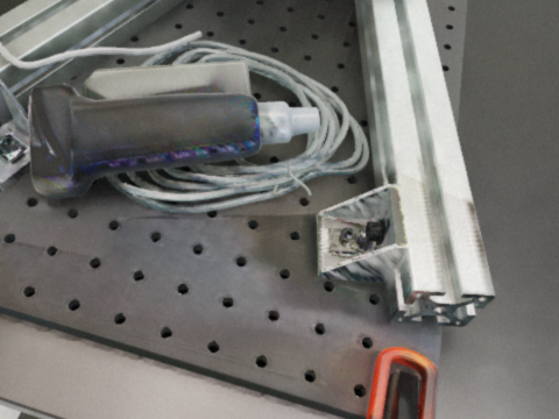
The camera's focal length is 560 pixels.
How far do you reckon the dark grey cylinder at pixel column 119, row 107 is from pixel column 305, row 232 (centimeters)?

about 12.5cm

how far is pixel column 360, row 40 from pixel column 552, row 233 in real life
(Unit: centimeters)

about 18.8cm

What's the length of the vector from pixel column 216, row 297 to pixel column 44, row 403 (centimeters)?

about 9.7cm

How far off is pixel column 98, row 242 from pixel column 22, row 283 (centimeters)?

about 4.3cm

am i right that pixel column 552, row 233 is further from camera than the dark grey cylinder at pixel column 119, row 107

yes

Estimate depth: pixel column 98, row 242. (Unit: centimeters)

about 30.4cm

